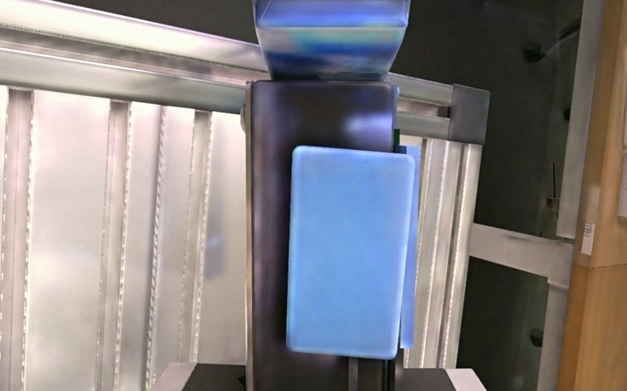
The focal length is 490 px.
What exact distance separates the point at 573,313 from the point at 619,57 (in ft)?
1.089

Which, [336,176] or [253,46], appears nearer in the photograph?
[336,176]

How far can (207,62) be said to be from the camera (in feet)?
0.809

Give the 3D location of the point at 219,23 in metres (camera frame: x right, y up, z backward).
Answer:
(-0.212, 0.388, -1.095)

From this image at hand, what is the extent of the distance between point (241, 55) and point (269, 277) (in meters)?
0.210

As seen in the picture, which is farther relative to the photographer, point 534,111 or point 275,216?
point 534,111

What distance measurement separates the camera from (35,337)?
0.220m

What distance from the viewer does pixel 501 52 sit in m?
1.624

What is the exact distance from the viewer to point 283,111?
0.063 metres

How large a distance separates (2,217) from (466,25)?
1.545m

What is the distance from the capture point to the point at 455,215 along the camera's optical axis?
375mm

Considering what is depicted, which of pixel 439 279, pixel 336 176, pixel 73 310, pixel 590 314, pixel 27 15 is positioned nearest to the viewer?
pixel 336 176

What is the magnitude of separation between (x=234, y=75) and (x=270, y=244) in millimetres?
218

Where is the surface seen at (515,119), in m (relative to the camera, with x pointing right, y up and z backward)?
(0.710, 0.266, -1.709)

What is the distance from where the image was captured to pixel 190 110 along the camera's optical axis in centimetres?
24.5

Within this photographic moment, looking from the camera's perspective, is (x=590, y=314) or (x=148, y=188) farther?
(x=590, y=314)

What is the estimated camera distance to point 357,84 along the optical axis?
0.206 feet

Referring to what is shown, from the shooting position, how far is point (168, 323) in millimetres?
253

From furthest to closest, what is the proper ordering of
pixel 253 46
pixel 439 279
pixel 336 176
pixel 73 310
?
pixel 439 279 > pixel 253 46 > pixel 73 310 > pixel 336 176

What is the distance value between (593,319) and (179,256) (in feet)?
1.994

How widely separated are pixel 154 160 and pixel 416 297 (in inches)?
8.23

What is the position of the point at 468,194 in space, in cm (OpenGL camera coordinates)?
(11.7, 0.0, -36.6)

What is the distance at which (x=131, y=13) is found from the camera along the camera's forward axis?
0.994m
